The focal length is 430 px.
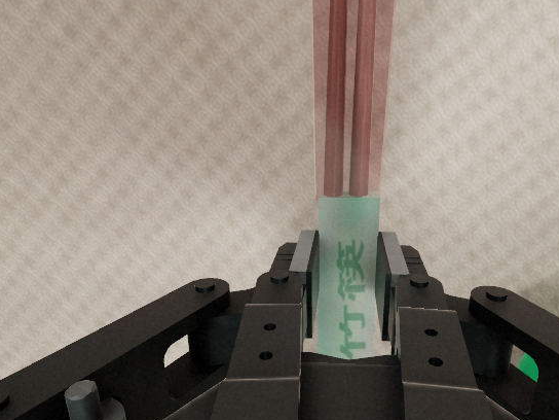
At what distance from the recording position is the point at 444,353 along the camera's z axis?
73 millimetres

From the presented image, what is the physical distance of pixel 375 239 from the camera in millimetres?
146

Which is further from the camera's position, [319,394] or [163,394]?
[163,394]

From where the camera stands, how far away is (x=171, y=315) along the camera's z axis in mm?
100

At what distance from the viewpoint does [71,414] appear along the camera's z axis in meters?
0.078

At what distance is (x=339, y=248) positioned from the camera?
0.149 meters

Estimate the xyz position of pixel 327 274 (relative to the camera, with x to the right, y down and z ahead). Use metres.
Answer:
(0.018, 0.024, 0.152)

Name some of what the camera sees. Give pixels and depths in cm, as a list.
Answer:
- chopsticks (344, 16): 12.8 cm

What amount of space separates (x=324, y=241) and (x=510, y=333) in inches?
2.78

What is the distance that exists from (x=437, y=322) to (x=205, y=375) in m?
0.059

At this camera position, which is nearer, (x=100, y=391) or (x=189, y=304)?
(x=100, y=391)

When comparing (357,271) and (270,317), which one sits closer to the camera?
(270,317)

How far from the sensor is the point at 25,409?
0.244ft

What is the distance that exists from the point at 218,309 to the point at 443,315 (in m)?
0.053

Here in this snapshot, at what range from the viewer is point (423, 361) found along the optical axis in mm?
72

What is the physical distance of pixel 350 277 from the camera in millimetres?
151

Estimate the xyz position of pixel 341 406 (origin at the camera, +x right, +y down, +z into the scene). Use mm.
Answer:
(11, 33, 71)

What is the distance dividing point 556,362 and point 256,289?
0.225 ft
